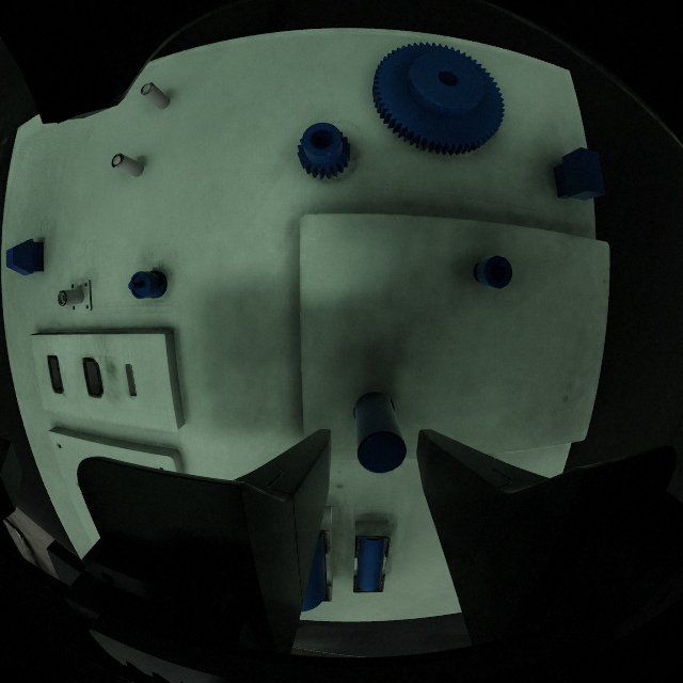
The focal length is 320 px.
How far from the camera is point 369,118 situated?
12.3 centimetres

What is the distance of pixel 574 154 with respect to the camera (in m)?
0.103

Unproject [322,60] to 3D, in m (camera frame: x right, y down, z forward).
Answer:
(-0.009, -0.138, 0.117)

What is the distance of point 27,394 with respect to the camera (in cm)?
15.4

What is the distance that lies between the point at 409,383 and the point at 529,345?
58 mm

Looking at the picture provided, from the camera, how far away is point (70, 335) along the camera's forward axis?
136mm

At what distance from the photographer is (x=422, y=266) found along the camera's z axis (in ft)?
0.402

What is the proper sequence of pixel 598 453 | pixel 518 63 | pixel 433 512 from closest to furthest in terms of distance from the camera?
pixel 433 512 < pixel 518 63 < pixel 598 453

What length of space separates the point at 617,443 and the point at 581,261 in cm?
14.0

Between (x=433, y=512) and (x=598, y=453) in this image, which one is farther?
(x=598, y=453)

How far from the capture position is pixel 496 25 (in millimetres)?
112

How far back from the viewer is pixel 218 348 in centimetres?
14.4

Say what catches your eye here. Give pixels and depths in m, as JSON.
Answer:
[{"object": "large blue gear", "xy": [437, 86], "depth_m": 0.101}, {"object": "blue peg", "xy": [382, 433], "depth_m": 0.097}, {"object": "thin blue cylinder", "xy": [370, 572], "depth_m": 0.153}, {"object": "small blue gear", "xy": [321, 155], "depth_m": 0.109}]

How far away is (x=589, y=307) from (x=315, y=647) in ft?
1.104

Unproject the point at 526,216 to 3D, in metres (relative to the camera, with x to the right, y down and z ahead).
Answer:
(0.089, -0.060, 0.130)

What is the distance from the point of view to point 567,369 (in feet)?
0.424

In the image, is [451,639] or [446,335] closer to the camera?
[446,335]

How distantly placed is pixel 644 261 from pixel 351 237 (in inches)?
7.40
